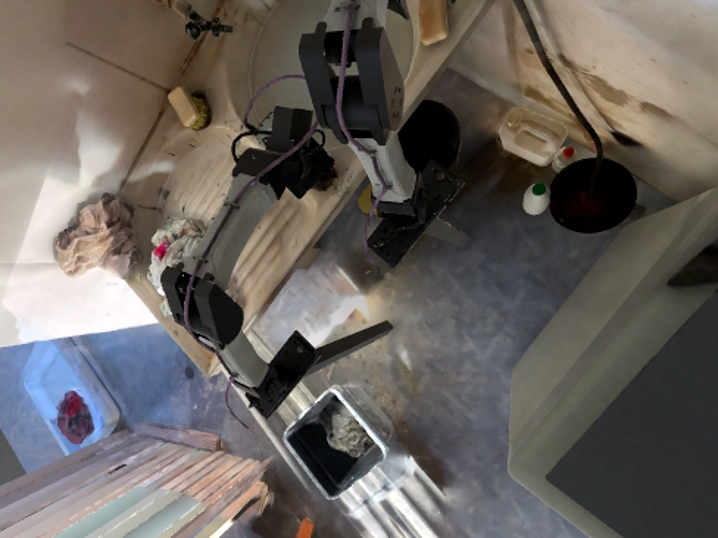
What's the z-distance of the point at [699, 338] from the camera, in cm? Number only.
73.9
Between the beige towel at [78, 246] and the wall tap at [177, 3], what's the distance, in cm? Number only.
62.6
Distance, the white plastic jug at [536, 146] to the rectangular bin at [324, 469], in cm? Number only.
136.8
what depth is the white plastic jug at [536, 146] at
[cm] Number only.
142.0
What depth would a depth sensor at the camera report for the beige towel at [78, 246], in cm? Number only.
103.2
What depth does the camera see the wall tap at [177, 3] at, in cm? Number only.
83.4
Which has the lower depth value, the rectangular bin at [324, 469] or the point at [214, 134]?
point at [214, 134]
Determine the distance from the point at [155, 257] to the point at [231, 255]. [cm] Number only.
54.3
